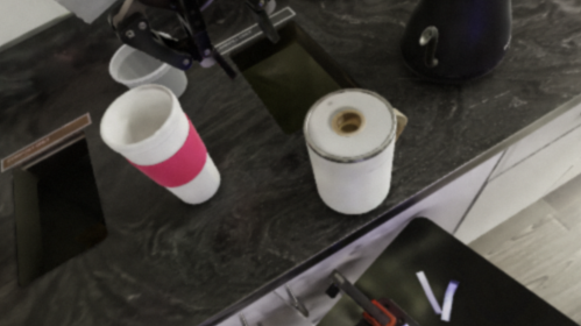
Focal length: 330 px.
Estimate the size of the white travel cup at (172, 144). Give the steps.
Actual span ≈ 16.7 cm
Edges: (116, 100), (219, 181)
Span in the image = √((219 - 116)² + (181 - 100)²) = 131 px
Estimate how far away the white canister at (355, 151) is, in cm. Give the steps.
Actual span ≈ 9.6 cm
Edges: (305, 138), (392, 161)
Span in the image = √((392 - 305)² + (161 - 138)²) = 90 px
Depth = focal length × actual span / span in the image = 330 × 9.6 / 90 = 35.2 cm
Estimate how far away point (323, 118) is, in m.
0.35
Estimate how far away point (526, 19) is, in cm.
52.4
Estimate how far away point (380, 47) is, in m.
0.56
